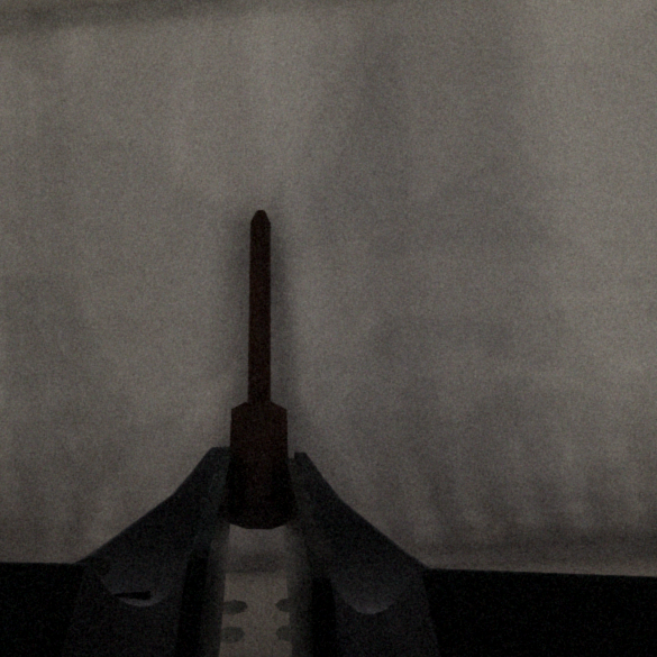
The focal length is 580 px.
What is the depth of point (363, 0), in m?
0.19
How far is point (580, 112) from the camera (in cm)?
18.7
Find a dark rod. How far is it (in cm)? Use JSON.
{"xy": [263, 483], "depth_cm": 13.0}
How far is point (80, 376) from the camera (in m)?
0.19
